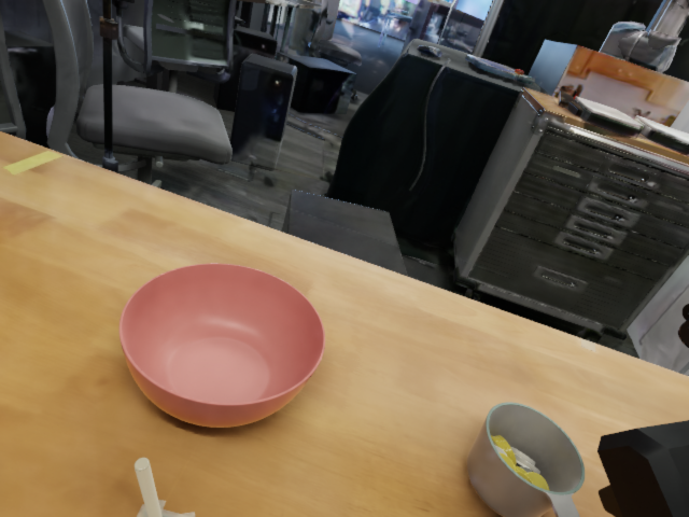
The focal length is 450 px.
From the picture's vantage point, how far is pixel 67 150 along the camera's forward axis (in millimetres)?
1302

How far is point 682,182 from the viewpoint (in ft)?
4.931

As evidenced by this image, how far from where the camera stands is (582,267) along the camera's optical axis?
5.629ft

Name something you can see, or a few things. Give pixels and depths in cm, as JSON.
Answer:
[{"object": "chair", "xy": [178, 136], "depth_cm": 139.0}, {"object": "stick", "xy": [153, 507], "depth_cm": 26.2}, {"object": "pinkish-red bowl", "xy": [242, 331], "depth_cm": 46.0}]

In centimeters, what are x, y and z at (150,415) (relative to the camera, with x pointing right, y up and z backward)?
(-15.9, -12.8, -36.4)

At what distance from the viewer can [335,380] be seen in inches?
17.69

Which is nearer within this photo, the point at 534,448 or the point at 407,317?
the point at 534,448

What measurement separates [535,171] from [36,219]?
4.900 feet

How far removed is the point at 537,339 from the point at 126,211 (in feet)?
1.906

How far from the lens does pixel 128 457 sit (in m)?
0.332

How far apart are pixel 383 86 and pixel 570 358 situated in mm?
1654

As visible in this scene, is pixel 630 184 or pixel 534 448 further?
pixel 630 184

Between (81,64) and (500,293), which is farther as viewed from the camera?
(500,293)

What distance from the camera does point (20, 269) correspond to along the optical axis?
0.455m

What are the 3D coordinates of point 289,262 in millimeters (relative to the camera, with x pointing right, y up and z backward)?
(-75, -5, -598)

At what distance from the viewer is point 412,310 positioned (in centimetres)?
58.6

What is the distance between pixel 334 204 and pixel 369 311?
841mm

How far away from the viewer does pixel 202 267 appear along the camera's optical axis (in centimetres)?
43.9
